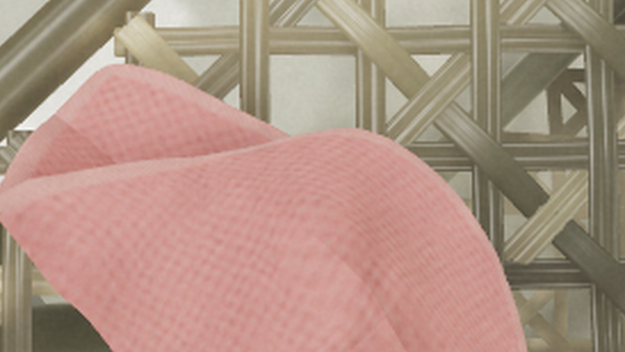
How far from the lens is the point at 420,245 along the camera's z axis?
20.8 cm

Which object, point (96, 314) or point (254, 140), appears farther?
point (254, 140)

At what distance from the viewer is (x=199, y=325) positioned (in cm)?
19.5

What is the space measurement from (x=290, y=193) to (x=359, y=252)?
21 mm

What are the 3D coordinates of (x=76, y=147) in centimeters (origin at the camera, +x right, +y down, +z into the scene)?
(-5.1, -0.6, 24.4)

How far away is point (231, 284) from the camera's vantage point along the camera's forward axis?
19.4cm

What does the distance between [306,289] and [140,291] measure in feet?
0.126

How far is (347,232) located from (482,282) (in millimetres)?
41

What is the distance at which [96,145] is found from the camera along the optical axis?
24.8 centimetres

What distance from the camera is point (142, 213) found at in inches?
8.32

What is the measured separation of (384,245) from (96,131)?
8.4cm

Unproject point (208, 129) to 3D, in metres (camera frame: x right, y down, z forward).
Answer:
(-0.023, -0.010, 0.248)

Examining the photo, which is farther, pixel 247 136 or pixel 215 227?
pixel 247 136

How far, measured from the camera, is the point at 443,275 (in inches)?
8.18

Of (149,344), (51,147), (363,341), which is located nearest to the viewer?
(363,341)

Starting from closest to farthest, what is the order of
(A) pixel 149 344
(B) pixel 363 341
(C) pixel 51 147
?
1. (B) pixel 363 341
2. (A) pixel 149 344
3. (C) pixel 51 147

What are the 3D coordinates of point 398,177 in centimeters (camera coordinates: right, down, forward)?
(1.7, 0.0, 22.0)

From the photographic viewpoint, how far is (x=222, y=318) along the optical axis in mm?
192

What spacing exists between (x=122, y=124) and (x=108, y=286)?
52 mm

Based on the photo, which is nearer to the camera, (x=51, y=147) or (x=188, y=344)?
(x=188, y=344)

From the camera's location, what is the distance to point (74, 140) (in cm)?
24.6

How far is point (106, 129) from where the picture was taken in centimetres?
24.9

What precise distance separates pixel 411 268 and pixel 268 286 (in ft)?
0.090
